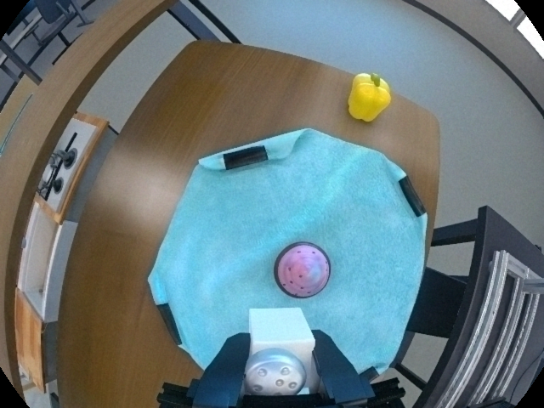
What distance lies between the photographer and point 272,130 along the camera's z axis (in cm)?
24.5

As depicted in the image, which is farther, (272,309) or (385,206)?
(385,206)

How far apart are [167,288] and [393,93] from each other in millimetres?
394

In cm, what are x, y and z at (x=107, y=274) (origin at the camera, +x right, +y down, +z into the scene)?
(-20.1, 8.7, 20.4)

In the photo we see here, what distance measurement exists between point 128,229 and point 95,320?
0.451ft

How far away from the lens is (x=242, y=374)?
0.214 ft

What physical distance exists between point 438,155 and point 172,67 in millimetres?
422

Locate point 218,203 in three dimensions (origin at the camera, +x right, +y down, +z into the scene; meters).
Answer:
(-0.055, 0.000, 0.223)

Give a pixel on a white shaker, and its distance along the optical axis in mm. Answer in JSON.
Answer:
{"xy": [281, 370], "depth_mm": 67}

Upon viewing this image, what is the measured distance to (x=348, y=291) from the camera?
0.202m

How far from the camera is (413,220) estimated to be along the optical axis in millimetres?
219

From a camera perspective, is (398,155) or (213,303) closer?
(213,303)

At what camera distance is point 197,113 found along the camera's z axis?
25.2 cm

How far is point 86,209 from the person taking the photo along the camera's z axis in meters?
0.222

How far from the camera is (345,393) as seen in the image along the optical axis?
0.052 m

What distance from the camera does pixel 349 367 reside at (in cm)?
6.5

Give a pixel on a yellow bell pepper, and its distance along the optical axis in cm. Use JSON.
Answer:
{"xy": [376, 92], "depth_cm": 20.1}

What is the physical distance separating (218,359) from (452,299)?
65.0 centimetres

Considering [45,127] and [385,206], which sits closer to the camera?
[45,127]
